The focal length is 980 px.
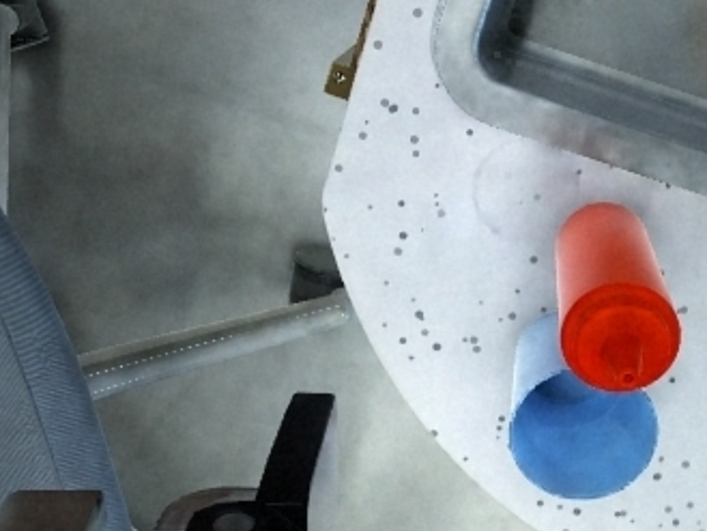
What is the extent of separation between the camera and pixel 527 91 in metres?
0.344

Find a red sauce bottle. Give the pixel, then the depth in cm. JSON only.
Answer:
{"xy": [609, 244], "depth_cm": 30.7}

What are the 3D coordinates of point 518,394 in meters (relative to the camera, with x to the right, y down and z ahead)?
(0.054, 0.042, 0.315)

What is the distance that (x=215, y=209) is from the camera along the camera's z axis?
3.156ft

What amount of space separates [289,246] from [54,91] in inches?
10.06

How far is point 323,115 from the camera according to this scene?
922 mm

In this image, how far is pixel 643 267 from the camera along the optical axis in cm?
29.0

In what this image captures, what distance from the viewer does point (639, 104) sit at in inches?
15.04

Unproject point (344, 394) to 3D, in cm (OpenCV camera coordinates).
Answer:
(-0.7, 13.2, 100.7)

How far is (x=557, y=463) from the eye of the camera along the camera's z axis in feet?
1.101

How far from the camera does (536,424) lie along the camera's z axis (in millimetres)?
353

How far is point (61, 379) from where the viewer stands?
0.532 metres
